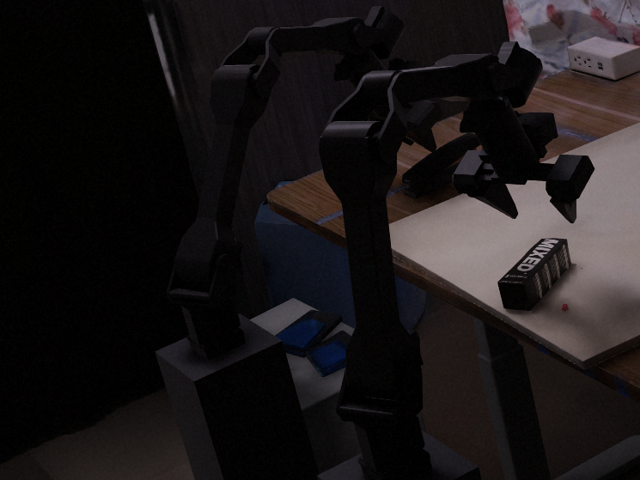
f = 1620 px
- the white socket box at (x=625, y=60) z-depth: 291 cm
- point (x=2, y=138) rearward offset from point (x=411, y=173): 118 cm
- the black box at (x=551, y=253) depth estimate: 218 cm
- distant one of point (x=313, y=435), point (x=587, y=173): Point (x=313, y=435)
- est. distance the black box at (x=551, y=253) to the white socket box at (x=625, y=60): 85 cm
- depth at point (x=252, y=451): 229 cm
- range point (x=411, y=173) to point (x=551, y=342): 65 cm
